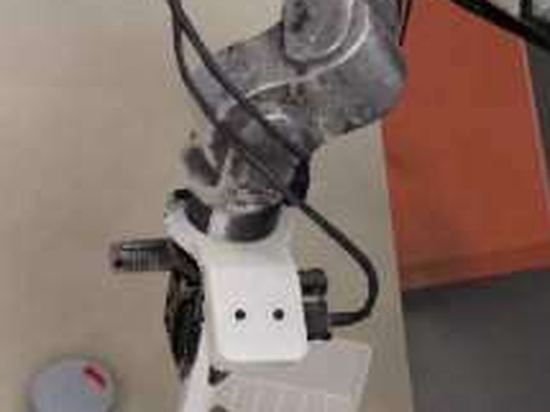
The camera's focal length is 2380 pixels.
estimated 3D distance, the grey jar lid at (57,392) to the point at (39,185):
0.16 m
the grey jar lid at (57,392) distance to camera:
1.39 m
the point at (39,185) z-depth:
1.49 m
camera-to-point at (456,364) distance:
2.35 m
